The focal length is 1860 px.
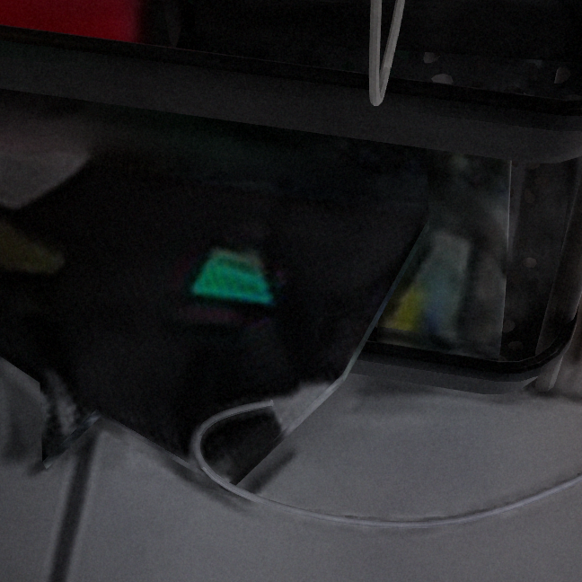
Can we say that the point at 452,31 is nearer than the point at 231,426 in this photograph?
Yes

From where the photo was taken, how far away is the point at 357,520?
0.94 metres

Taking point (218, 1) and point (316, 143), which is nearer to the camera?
point (218, 1)

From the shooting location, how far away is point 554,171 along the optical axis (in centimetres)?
99.8

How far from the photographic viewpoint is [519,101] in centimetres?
63.3

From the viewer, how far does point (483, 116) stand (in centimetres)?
64.1

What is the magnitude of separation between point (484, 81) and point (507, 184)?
0.747ft

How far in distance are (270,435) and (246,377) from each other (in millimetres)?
30

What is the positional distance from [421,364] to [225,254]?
10.9cm

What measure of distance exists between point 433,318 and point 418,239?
0.129ft

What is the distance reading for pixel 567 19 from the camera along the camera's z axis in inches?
26.66

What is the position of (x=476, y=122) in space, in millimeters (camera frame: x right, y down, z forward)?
(66, -60, 659)

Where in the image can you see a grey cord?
[305, 513]

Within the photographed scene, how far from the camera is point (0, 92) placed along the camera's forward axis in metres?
0.90

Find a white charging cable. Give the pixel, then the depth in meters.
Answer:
[376, 96], 0.587 meters

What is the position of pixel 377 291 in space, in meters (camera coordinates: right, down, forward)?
(0.041, 0.000, 0.885)

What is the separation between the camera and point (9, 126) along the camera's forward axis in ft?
2.92

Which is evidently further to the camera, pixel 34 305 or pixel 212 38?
pixel 34 305

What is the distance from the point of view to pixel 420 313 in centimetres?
89.7
